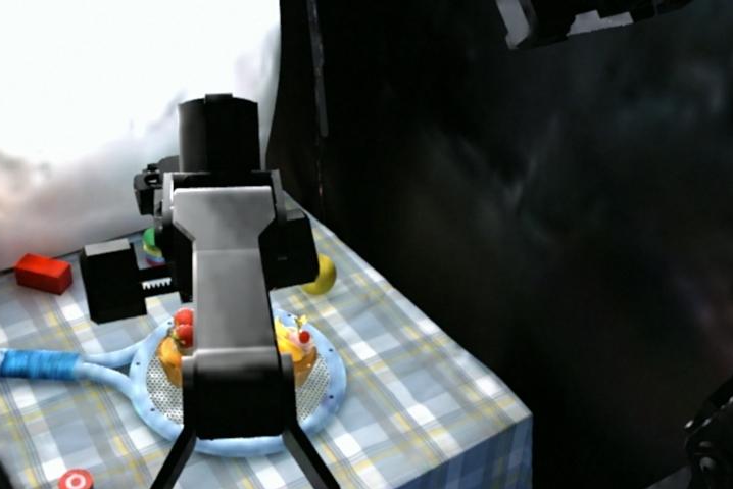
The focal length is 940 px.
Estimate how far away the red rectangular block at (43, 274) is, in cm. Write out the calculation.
Physical size ≈ 7.0 cm
Edge pixels: (14, 267), (73, 281)
Size in the image = √((73 − 14)² + (281 − 267)²) = 61 px
Depth = focal length × physical size / size in the image = 940 × 7.0 / 61 = 107.9 cm
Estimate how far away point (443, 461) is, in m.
0.922
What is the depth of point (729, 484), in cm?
78.1
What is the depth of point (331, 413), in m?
0.957
